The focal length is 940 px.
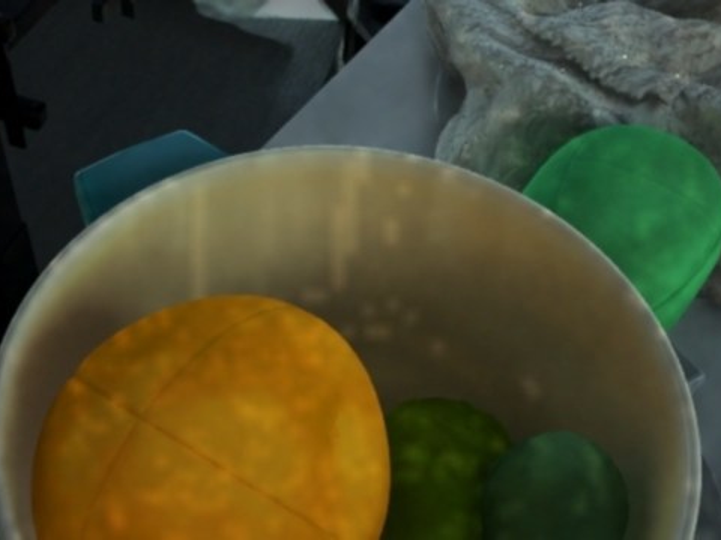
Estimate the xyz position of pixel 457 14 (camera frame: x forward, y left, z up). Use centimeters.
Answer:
(32.6, -3.4, 8.9)

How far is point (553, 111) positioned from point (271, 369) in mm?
163

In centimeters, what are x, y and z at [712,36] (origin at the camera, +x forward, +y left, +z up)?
(32.6, -12.4, 8.2)

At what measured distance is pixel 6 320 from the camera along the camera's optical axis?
1.263 metres

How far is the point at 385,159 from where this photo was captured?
0.675 ft

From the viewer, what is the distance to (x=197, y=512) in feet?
0.487

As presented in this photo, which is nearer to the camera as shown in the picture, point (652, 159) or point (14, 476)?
point (14, 476)

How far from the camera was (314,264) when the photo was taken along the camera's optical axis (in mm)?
231

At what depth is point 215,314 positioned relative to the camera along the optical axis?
16.6 centimetres

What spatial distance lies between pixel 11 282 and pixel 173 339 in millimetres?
1150

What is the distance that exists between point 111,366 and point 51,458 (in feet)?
0.057

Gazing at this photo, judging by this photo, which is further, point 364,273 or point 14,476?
point 364,273

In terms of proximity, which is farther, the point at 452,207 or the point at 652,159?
the point at 652,159

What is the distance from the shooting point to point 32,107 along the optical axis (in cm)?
83.5

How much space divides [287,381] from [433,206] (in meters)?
0.070

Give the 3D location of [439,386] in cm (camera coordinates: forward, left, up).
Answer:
(23.7, -2.0, -2.9)

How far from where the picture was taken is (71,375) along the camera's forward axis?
0.639ft

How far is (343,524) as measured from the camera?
0.522 feet

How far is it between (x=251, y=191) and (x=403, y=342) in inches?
2.41

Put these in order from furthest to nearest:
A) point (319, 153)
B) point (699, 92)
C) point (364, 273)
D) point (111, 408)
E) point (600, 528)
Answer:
point (699, 92) > point (364, 273) > point (319, 153) > point (600, 528) > point (111, 408)

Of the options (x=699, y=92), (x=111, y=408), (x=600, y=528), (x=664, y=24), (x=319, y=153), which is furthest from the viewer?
(x=664, y=24)

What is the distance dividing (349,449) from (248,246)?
7.3 centimetres

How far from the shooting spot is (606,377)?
0.200 metres
